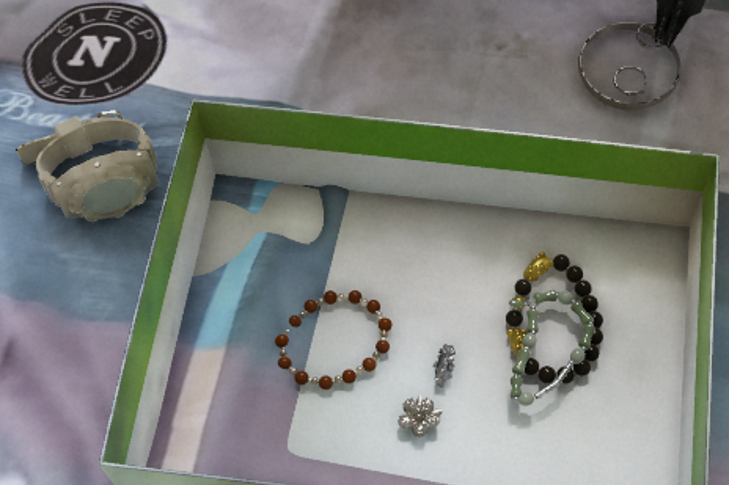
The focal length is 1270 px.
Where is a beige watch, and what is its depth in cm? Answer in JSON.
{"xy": [118, 175], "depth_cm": 67.4}
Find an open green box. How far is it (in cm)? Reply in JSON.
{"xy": [586, 200], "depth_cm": 68.6}
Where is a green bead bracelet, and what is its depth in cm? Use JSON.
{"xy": [520, 369], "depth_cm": 64.5}
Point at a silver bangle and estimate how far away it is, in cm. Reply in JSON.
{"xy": [677, 61], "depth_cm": 74.2}
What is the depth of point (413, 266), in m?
0.689
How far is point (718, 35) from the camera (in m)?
0.755
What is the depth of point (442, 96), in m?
0.736
